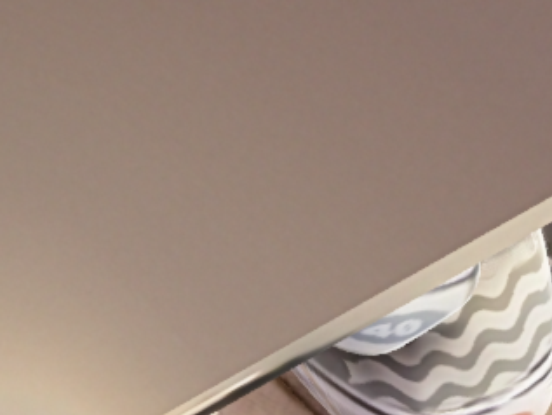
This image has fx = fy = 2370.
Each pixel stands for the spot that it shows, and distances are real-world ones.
As the crow flies, point (363, 332) to point (523, 396) is 82 mm.
In camera coordinates, point (495, 316) has a depth of 645 mm.
Relative to the camera, point (476, 351) sits at a depth of 649 mm.
From the viewpoint of this photo, point (425, 358) is 646 mm away.
The z-distance from the camera to point (523, 396) is 671 mm.
Point (363, 332) lies at roughly 608 mm from the camera.
In this image, the depth of point (528, 367) is roughly 664 mm.
The distance from the camera to point (420, 330) is 618 mm.
